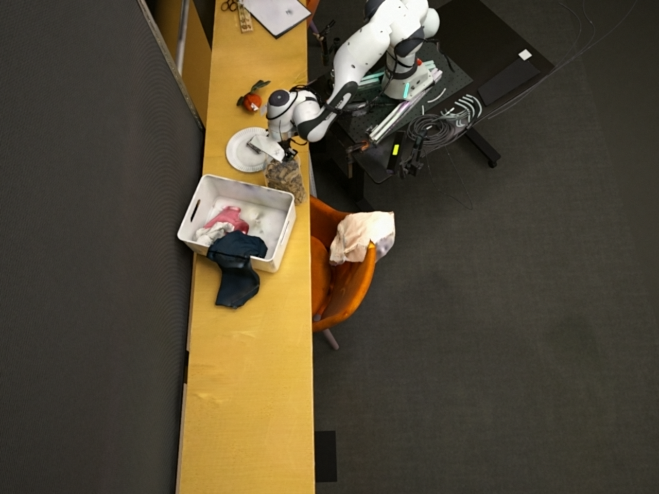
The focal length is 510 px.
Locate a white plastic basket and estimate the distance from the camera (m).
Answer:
[262, 211], 2.091 m

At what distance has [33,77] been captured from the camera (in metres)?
1.10

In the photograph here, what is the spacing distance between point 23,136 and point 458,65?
1.84 m

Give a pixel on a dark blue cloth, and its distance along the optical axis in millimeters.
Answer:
[236,272], 1948 millimeters

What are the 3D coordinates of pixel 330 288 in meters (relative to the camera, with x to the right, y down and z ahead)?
(0.006, 0.197, 2.392)

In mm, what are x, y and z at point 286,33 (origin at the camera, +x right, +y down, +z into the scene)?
(-207, -1027, 2457)

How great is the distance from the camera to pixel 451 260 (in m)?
2.76

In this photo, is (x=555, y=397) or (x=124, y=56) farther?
(x=555, y=397)

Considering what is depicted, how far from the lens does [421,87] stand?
85.52 inches

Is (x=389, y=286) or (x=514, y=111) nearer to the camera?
(x=389, y=286)

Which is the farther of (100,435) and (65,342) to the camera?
(100,435)

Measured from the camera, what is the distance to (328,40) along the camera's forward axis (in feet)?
11.13

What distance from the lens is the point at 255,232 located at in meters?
2.06

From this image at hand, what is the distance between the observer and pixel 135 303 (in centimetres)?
155.2

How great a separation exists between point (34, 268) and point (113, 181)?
0.45 meters

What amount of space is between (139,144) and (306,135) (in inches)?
21.25

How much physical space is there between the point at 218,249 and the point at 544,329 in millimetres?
1718

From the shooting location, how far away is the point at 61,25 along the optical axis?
1.22 metres

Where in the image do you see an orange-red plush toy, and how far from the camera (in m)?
(252, 99), 2.229 m

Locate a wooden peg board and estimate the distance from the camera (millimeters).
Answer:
(243, 19), 2488 millimeters

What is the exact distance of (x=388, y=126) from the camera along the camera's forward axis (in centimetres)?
213.6

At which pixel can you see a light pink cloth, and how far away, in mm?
[375, 225], 1982 mm
